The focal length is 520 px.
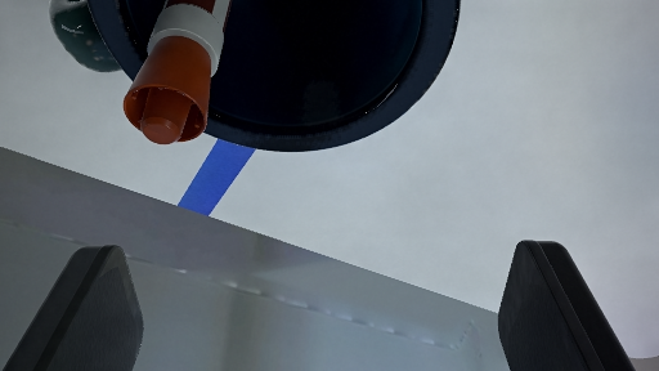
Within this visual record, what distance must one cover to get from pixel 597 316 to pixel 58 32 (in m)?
0.17

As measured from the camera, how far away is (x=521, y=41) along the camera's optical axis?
25.4 cm

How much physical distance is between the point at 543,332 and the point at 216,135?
132 millimetres

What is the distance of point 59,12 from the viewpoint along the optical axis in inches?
6.32

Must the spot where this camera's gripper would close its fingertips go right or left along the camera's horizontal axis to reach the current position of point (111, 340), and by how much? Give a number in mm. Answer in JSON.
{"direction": "left", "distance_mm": 31}

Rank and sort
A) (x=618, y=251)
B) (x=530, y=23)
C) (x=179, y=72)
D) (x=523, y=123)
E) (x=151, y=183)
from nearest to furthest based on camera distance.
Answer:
(x=179, y=72) < (x=530, y=23) < (x=523, y=123) < (x=151, y=183) < (x=618, y=251)

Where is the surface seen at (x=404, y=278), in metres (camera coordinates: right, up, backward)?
(0.064, -0.080, -0.441)

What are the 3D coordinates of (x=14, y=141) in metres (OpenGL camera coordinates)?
(-0.196, 0.028, -0.321)

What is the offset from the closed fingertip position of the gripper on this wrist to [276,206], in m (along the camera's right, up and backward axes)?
(-0.037, -0.001, -0.277)

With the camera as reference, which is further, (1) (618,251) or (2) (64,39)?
(1) (618,251)

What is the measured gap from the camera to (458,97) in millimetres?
282

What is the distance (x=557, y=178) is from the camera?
333mm

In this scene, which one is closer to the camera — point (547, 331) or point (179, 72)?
point (547, 331)

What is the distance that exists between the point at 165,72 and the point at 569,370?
0.324 ft

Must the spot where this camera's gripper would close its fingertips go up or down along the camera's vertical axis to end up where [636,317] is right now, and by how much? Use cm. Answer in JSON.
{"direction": "down", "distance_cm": 11.0}

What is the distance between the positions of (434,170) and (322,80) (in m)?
0.16

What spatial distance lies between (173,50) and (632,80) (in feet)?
0.81

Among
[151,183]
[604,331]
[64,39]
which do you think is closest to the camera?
[604,331]

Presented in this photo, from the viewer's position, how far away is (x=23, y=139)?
1.050 ft

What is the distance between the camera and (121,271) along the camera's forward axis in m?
0.08

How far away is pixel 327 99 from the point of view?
0.18m

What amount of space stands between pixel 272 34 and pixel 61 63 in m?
0.14

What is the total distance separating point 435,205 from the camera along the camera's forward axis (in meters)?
0.36

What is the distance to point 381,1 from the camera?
19.2 centimetres

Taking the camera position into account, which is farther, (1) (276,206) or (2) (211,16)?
(1) (276,206)

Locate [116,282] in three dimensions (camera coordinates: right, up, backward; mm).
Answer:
(-32, -15, -78)

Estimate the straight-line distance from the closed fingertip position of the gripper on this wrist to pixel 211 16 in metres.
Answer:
0.08
